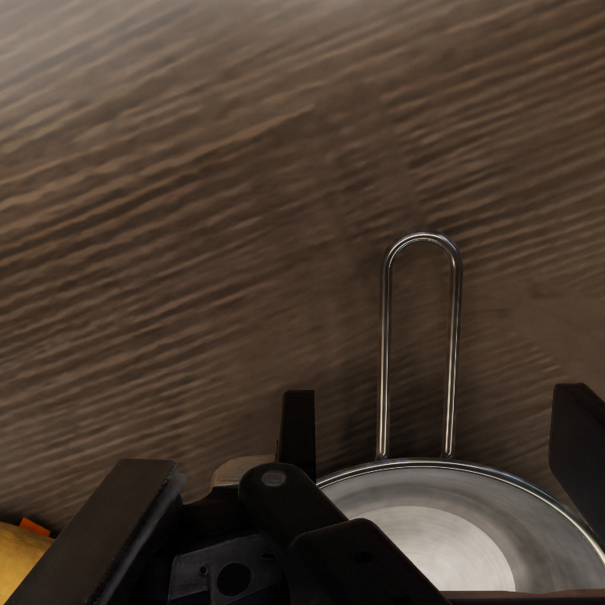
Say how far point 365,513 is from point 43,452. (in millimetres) About 110mm, straight-line.
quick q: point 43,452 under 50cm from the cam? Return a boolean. True
